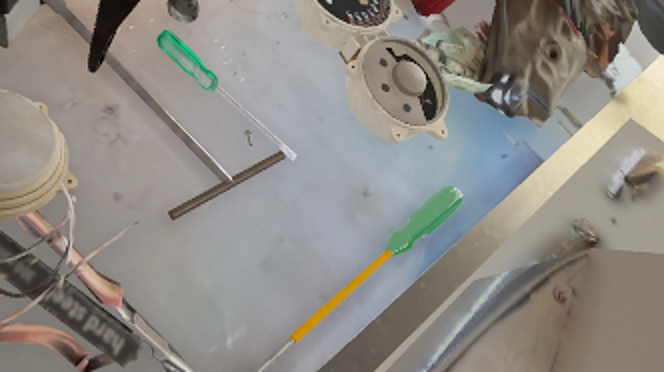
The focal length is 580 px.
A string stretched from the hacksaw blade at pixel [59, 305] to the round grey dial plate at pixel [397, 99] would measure 31.6 cm.
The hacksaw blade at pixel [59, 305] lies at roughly 34.4 cm from the camera.
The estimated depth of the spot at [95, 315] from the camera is 35.1 cm.
